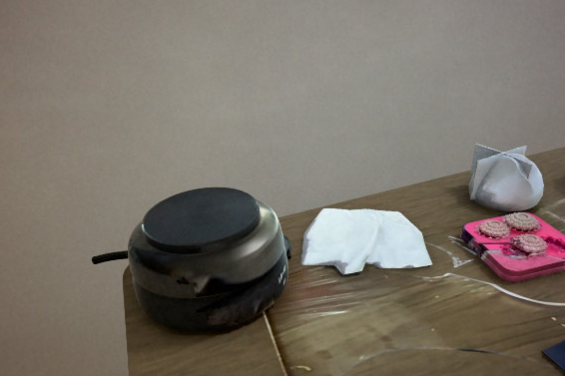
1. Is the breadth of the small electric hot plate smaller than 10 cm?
nope
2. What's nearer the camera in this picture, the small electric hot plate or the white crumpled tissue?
the small electric hot plate
